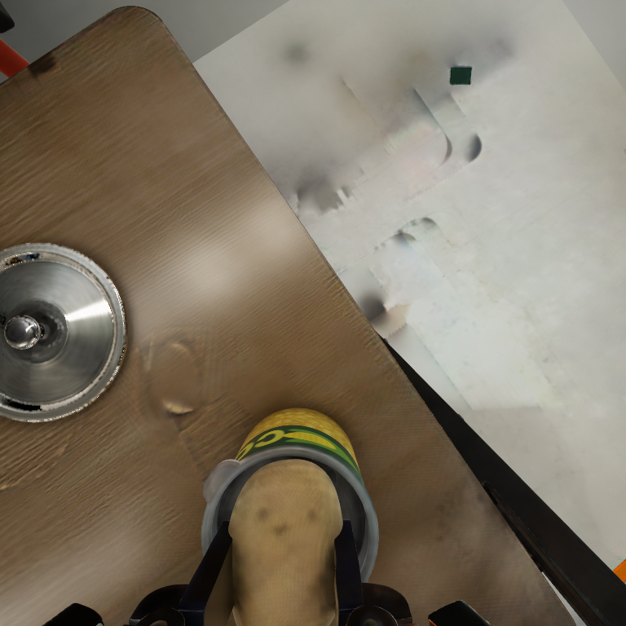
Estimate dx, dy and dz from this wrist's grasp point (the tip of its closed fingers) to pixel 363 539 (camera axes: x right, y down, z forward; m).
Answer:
(0.029, 0.007, 0.010)

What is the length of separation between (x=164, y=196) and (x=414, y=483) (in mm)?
212

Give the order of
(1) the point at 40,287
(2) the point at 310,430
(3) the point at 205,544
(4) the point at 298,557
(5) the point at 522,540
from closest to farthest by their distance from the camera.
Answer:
1. (4) the point at 298,557
2. (3) the point at 205,544
3. (2) the point at 310,430
4. (1) the point at 40,287
5. (5) the point at 522,540

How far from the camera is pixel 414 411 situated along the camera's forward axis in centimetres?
17.6

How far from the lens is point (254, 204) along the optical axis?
17.9 centimetres

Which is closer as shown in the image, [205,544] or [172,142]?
[205,544]

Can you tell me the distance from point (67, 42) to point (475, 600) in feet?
1.265

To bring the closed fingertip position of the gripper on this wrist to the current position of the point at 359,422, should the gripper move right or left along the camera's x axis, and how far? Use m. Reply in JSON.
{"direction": "right", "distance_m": 0.034}

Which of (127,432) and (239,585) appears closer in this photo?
(239,585)

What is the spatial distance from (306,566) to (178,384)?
0.114 m

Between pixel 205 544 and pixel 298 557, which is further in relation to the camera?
pixel 205 544

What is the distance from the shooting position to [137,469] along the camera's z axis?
175mm

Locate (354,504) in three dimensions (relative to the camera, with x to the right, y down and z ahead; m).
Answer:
(0.016, 0.075, 0.126)

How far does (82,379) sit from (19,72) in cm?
17.8

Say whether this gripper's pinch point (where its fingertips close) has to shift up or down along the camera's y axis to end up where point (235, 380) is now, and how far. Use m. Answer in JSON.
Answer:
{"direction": "up", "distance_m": 0.045}

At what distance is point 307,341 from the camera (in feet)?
0.581

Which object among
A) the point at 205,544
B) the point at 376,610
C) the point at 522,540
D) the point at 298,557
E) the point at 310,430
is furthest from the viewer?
the point at 522,540

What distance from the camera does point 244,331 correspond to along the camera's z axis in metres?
0.177

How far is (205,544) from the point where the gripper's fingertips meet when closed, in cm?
3.1

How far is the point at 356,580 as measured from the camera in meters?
0.086

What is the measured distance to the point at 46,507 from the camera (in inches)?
6.88

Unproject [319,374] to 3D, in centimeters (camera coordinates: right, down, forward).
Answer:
(0.3, 3.4, 17.7)

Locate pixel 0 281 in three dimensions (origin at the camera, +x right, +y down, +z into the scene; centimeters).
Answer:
(-17.4, -1.7, 17.7)

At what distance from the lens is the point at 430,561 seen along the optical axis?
17.4 cm

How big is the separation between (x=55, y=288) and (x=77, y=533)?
13.5cm

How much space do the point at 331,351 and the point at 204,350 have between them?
0.070 metres

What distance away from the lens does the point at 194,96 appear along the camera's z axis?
0.181m
